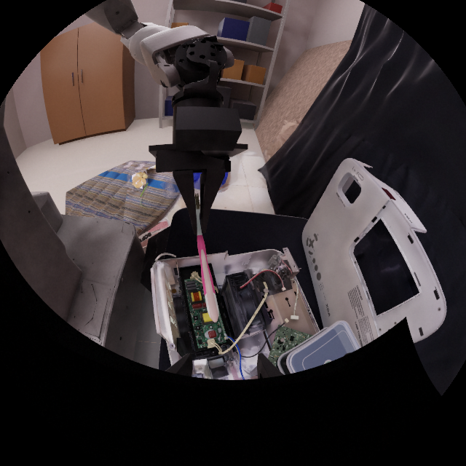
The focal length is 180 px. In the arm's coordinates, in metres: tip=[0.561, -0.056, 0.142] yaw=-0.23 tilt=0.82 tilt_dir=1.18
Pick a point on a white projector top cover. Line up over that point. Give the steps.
White projector top cover: at (341, 299)
Going straight down, the gripper lands at: (210, 360)
Offset right in the picture ≈ 0.218 m
Offset up in the picture ≈ 0.082 m
Picture right, in the arm's axes = (cos(yaw), sin(yaw)) = (cos(-0.23), sin(-0.23)) = (0.974, -0.228)
Picture up, in the arm's axes = (-sin(yaw), cos(yaw)) = (0.228, 0.974)
Move = offset right × picture right + offset up × picture up = 0.218 × (0.974, -0.228) + 0.082 × (0.228, 0.974) = (0.231, 0.030) m
New position = tip + move = (0.561, -0.056) + (0.231, 0.030) = (0.792, -0.026) m
Length of the move = √(0.231² + 0.030²) = 0.233 m
Lined up to begin with (within 0.02 m)? 0.233 ≥ 0.02, so no
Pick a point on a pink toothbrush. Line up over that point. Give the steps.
Pink toothbrush: at (210, 288)
Going straight down, the gripper lands at: (210, 360)
Offset right in the picture ≈ -0.010 m
Offset up in the picture ≈ 0.070 m
Picture right, in the arm's axes = (cos(yaw), sin(yaw)) = (cos(-0.23), sin(-0.23)) = (0.974, -0.228)
Picture up, in the arm's axes = (-sin(yaw), cos(yaw)) = (0.228, 0.974)
Move = offset right × picture right + offset up × picture up = -0.010 × (0.974, -0.228) + 0.070 × (0.228, 0.974) = (0.006, 0.070) m
New position = tip + move = (0.561, -0.056) + (0.006, 0.070) = (0.567, 0.014) m
Length of the move = √(0.006² + 0.070²) = 0.070 m
Lined up to begin with (within 0.02 m)? 0.070 ≥ 0.02, so no
